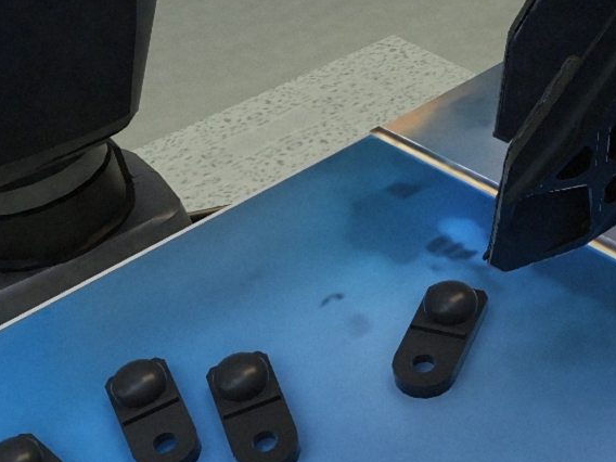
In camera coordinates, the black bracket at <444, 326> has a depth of twenty-two centimetres.
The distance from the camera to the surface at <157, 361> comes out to twenty-four centimetres.
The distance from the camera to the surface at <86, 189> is thirty-nine centimetres.
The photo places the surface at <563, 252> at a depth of seventeen centimetres.
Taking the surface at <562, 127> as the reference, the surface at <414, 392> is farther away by six centimetres.
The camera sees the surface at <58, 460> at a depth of twenty-one centimetres.
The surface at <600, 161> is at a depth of fifteen centimetres.
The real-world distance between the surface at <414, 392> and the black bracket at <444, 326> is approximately two centimetres.
